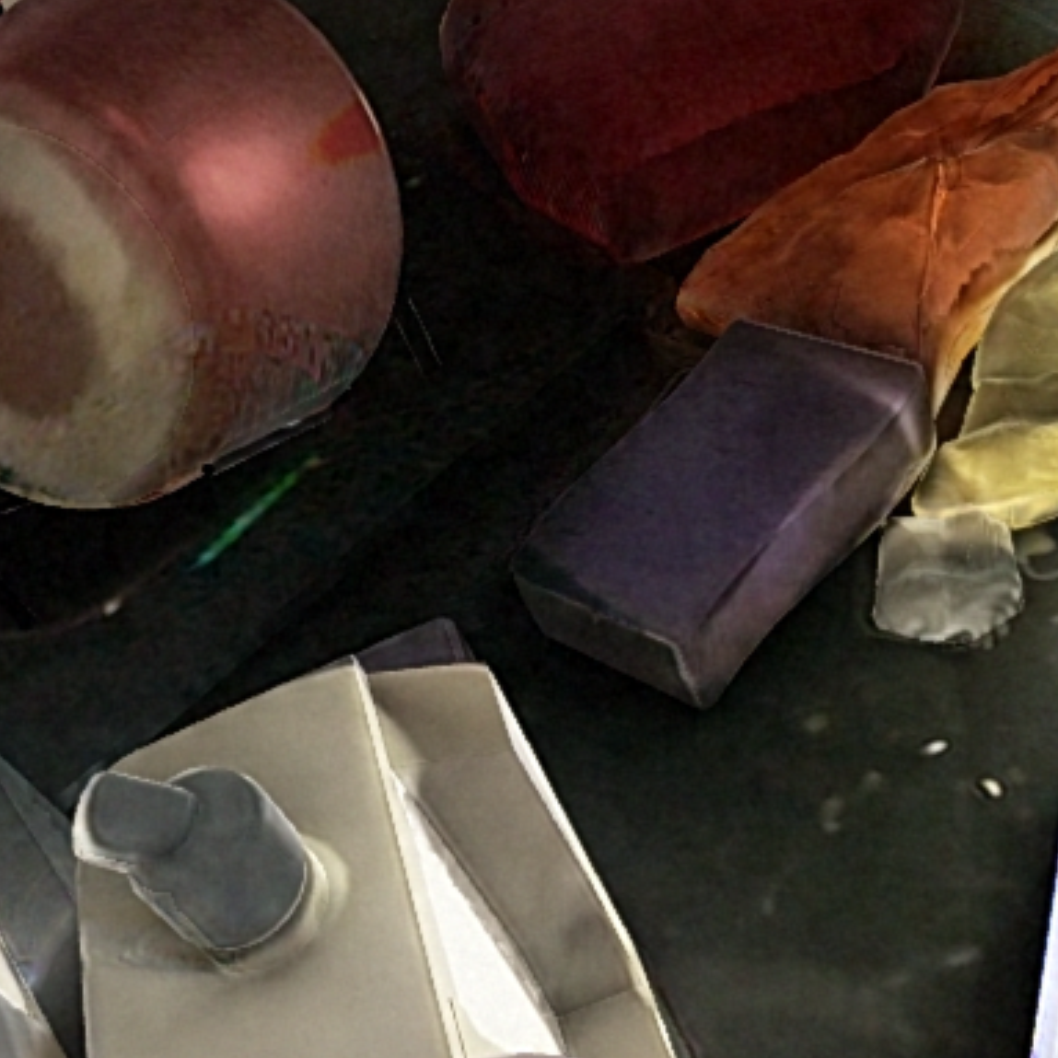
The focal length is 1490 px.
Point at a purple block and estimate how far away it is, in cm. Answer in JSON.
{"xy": [680, 567], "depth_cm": 42.8}
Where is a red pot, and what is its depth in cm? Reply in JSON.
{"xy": [117, 122], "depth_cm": 37.8}
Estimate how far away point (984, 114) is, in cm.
47.5
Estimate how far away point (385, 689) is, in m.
0.332
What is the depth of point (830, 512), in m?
0.430
